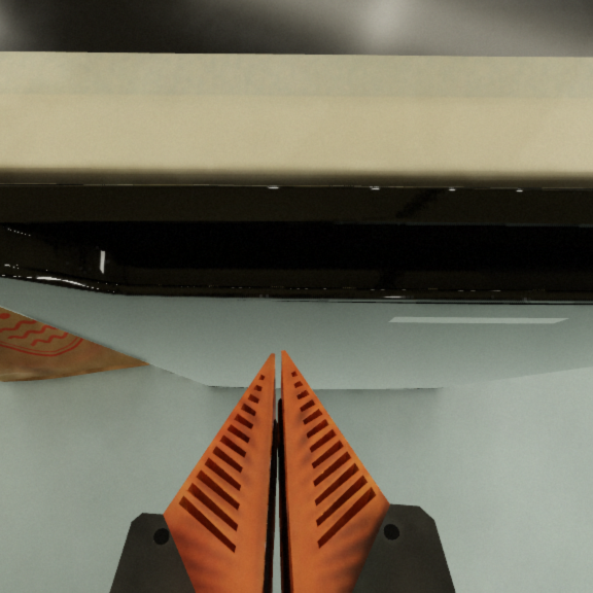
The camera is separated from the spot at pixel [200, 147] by 7.0 in.
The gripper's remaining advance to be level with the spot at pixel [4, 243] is 2.9 in.
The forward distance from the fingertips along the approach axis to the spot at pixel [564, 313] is 3.4 in.
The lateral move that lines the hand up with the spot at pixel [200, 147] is 1.1 in to the left.
